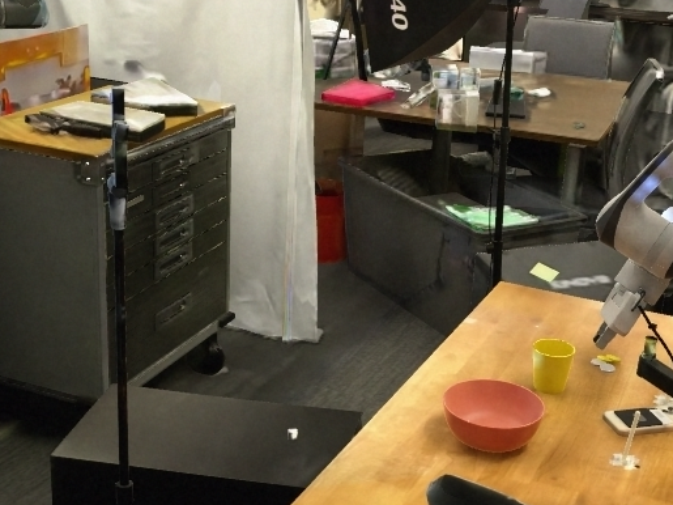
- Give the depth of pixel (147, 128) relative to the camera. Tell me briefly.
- Roughly 2.93 metres.
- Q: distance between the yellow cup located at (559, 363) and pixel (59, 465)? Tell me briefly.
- It's about 1.01 metres.
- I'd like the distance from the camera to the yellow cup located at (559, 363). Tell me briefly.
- 1.96 metres, roughly.
